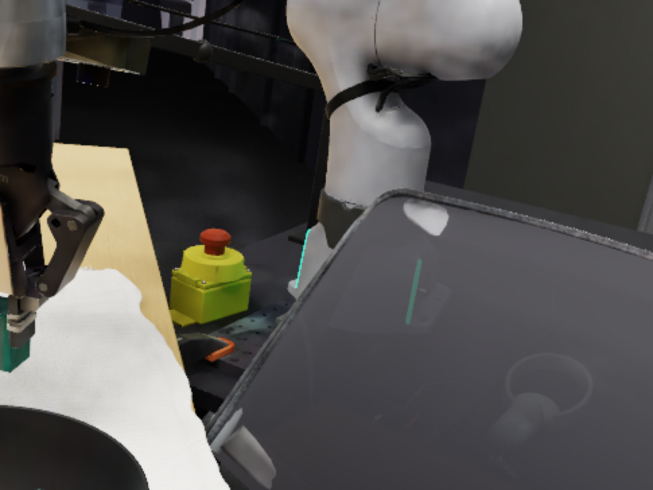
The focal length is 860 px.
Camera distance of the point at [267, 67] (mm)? about 1232 millimetres
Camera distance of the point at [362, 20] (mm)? about 889 millimetres
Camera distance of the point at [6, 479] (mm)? about 487 millimetres
